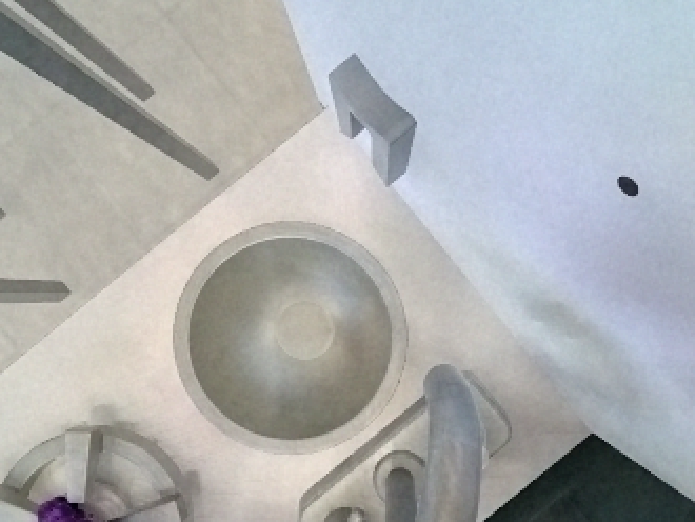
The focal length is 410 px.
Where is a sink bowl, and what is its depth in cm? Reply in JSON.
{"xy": [243, 329], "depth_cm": 33.1}
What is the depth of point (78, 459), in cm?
26.1
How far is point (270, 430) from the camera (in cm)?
29.5
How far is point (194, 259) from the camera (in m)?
0.285
